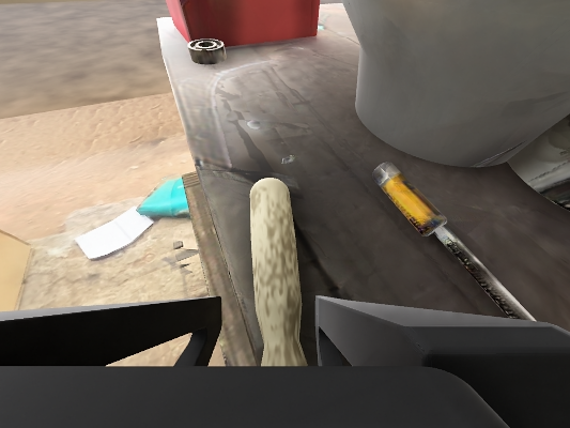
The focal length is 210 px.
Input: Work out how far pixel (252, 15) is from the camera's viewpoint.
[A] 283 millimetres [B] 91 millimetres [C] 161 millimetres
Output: A
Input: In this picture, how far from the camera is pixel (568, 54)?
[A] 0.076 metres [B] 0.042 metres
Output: A
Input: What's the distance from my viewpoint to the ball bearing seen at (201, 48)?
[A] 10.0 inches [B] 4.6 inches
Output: A
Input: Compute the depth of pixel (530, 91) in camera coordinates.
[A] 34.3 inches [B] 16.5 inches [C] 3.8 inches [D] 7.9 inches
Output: C
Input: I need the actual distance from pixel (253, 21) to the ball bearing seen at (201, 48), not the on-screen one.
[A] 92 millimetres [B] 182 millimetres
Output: A
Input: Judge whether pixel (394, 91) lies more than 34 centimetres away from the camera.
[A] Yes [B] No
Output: B
